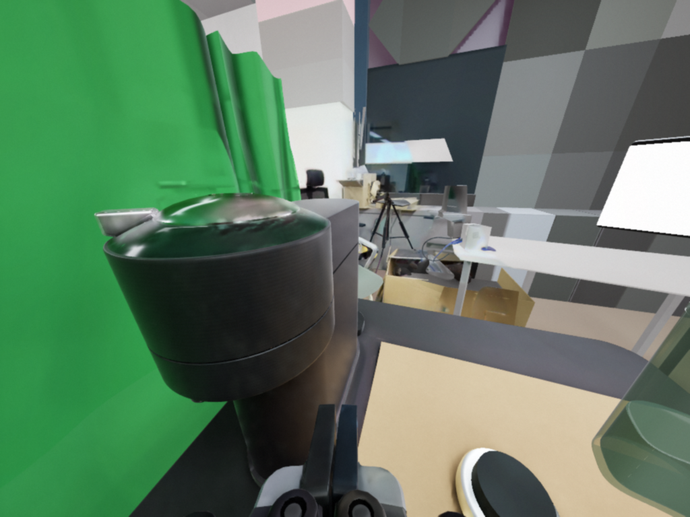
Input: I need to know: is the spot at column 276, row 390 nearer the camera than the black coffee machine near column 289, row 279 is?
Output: Nope
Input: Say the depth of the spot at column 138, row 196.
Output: 27.1 cm
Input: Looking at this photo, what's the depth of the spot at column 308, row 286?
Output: 12.9 cm
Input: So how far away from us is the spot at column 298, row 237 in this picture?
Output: 11.7 cm
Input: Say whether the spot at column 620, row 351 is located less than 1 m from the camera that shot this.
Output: Yep
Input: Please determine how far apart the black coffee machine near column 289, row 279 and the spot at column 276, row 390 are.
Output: 12.3 cm
